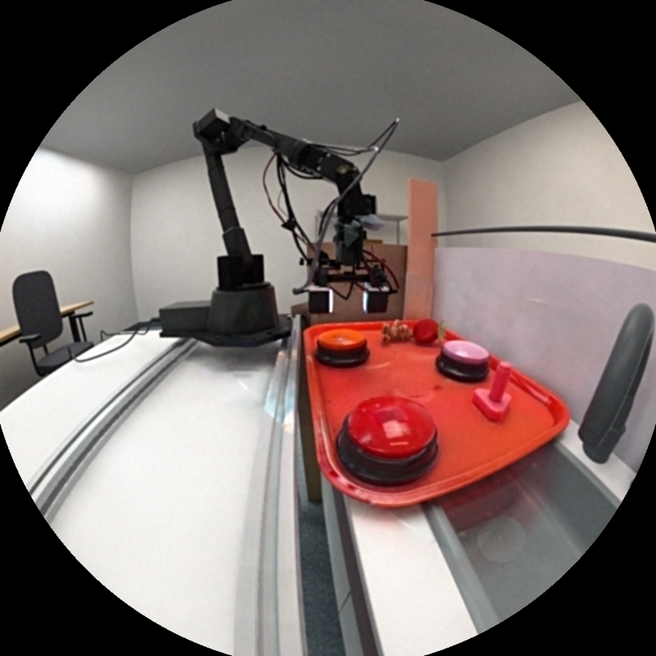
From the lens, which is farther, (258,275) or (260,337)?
(258,275)

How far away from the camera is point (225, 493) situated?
0.425ft

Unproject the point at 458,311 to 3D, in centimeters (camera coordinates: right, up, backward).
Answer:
(27.7, 3.6, -44.7)

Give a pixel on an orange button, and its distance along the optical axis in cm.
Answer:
(337, 344), 33.0 cm

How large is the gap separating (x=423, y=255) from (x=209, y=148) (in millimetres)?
508

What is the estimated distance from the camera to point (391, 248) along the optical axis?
0.52 metres

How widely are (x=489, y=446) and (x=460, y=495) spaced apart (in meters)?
0.07

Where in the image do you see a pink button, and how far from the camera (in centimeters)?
[452, 362], 28.6 centimeters

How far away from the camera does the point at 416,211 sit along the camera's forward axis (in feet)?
1.59

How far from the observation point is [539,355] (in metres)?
0.24

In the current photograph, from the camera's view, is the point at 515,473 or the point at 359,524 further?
the point at 515,473

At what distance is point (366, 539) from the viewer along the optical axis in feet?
0.35

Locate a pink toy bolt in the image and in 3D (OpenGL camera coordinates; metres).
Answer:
[496,406], at (0.181, -0.084, -0.197)

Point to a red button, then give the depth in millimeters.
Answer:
[364, 441], 150 millimeters

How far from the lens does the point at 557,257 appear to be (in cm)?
19.3

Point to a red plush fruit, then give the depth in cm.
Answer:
(429,331), 39.7 cm

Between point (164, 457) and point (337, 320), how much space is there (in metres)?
0.46

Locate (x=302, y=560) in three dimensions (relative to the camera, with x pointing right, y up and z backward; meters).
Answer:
(-0.087, -0.785, -0.513)

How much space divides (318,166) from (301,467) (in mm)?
1114

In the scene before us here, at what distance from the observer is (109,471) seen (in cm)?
11.4

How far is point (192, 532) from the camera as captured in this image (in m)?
0.09

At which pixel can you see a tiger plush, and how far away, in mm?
[387,332], 417 mm

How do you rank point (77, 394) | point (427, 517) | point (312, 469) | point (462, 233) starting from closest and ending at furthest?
point (427, 517), point (77, 394), point (462, 233), point (312, 469)
